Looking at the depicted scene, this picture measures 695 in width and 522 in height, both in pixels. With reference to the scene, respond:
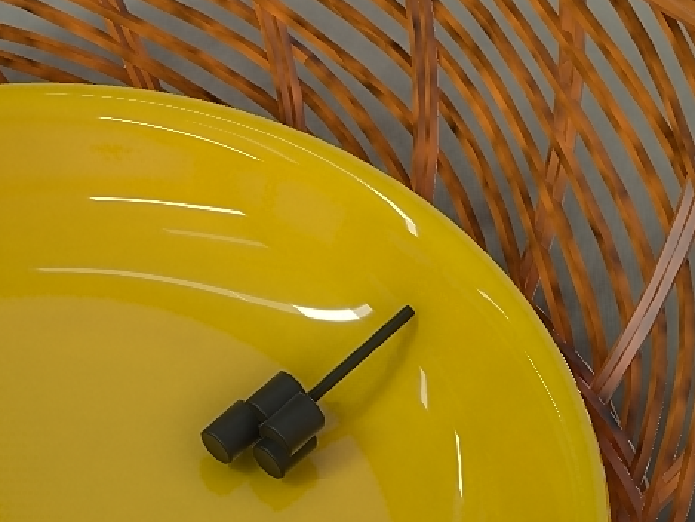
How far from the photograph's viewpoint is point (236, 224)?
1.408 ft

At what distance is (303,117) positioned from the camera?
45.0cm

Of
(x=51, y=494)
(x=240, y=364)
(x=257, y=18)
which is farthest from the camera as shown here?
(x=257, y=18)

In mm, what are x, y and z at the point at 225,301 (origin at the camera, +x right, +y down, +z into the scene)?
(-25, 8, 426)

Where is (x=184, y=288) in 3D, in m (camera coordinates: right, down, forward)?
(-0.033, 0.006, 0.428)

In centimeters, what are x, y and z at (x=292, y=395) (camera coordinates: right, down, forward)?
(-1.0, 2.5, 39.8)

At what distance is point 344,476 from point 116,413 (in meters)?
0.05

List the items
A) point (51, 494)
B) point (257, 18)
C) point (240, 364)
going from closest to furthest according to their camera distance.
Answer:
point (51, 494)
point (240, 364)
point (257, 18)

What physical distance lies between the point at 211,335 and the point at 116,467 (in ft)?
0.12

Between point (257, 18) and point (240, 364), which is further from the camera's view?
point (257, 18)

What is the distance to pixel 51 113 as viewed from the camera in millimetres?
427

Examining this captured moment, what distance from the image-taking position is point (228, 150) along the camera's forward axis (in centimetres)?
42.6

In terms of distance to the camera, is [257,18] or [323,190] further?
[257,18]

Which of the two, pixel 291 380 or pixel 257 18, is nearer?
pixel 291 380

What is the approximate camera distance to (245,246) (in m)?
0.43

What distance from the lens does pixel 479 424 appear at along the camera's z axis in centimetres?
39.8

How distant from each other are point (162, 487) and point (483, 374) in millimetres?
64

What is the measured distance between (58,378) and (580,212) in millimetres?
123

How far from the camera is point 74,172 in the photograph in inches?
16.96

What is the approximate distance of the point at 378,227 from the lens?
41.6cm

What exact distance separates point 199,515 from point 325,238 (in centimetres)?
6.5

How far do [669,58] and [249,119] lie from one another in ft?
0.38

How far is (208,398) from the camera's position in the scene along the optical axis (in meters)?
0.41
